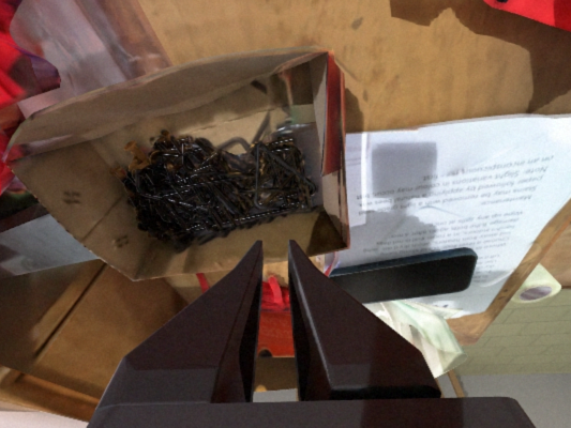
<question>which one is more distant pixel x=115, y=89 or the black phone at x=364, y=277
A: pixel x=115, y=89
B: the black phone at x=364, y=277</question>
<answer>B</answer>
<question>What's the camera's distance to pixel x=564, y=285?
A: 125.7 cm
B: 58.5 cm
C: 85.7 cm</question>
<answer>C</answer>
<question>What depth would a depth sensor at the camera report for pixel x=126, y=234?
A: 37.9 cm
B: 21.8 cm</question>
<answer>B</answer>
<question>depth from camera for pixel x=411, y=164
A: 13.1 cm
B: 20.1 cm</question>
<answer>B</answer>
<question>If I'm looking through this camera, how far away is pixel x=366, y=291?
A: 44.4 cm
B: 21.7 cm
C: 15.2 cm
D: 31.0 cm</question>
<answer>D</answer>
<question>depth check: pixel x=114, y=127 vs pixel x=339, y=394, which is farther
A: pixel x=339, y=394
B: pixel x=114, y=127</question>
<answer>B</answer>
